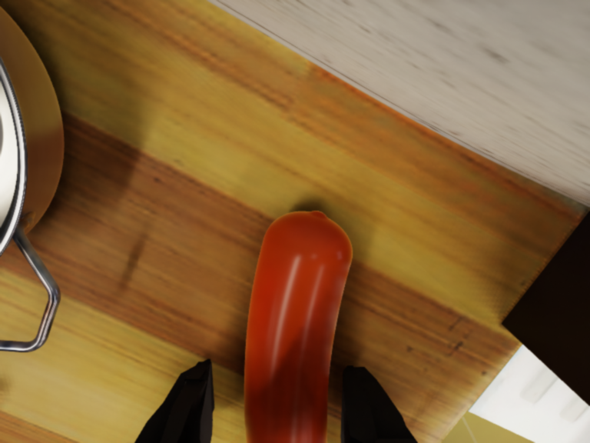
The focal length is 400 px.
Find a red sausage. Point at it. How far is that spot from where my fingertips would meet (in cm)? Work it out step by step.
Where the fingertips would meet: pixel (276, 391), depth: about 14.5 cm
Red sausage: pixel (289, 348), depth: about 11.3 cm
Forward = object depth - fingertip depth = 11.3 - 14.5 = -3.2 cm
Right of the fingertips: about 0.5 cm
Down from the fingertips: about -2.6 cm
Straight-line distance = sqrt(forward^2 + right^2 + down^2) = sqrt((-3.2)^2 + 0.5^2 + (-2.6)^2) = 4.2 cm
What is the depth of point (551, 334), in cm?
12.0
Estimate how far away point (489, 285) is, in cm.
13.8
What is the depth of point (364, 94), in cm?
12.0
